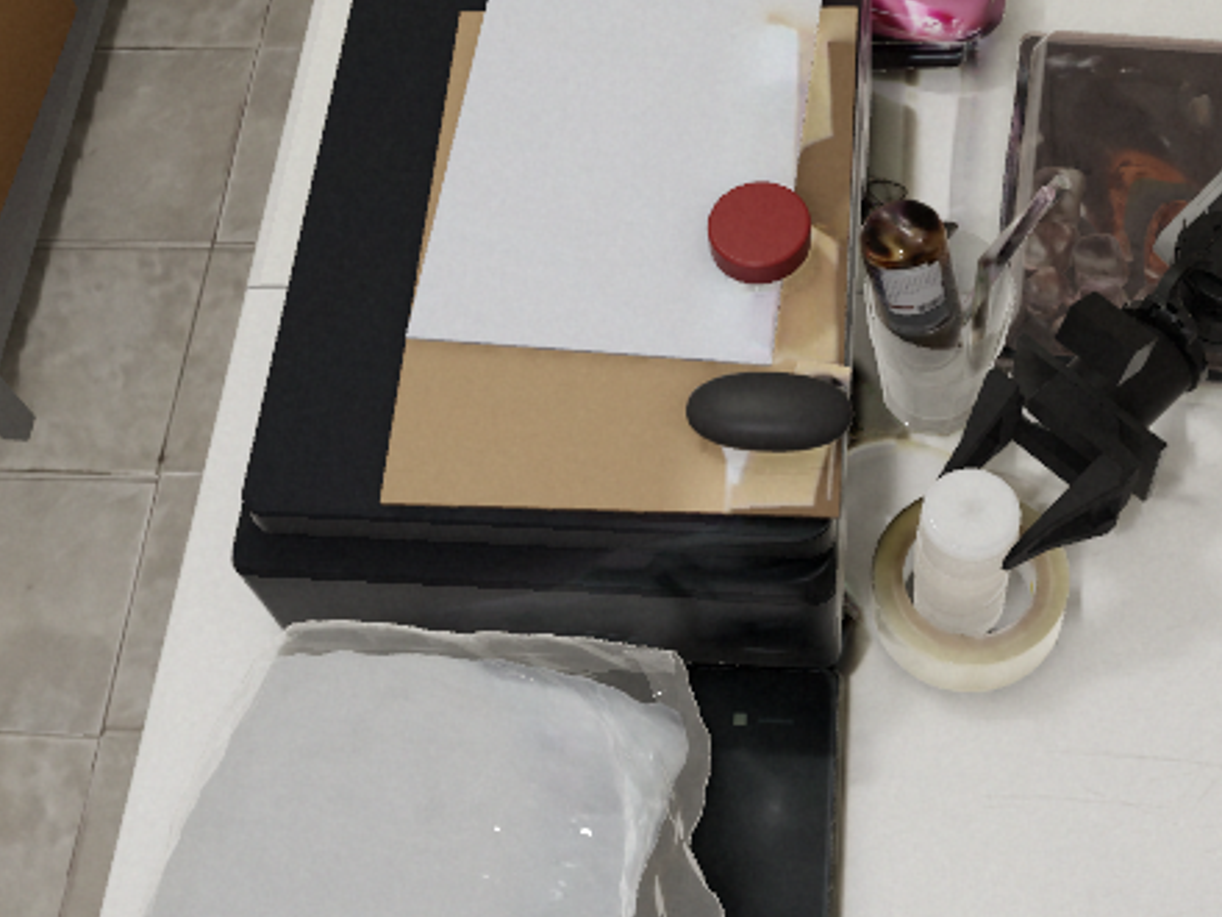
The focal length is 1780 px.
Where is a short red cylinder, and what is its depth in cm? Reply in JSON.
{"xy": [776, 248], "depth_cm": 99.2}
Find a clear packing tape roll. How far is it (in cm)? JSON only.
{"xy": [945, 662], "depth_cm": 101.4}
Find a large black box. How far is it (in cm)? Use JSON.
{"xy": [631, 596], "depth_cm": 99.3}
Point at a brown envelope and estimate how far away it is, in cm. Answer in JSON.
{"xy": [454, 423], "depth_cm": 99.2}
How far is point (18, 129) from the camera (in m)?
2.13
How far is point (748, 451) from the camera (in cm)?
96.3
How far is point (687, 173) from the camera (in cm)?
104.9
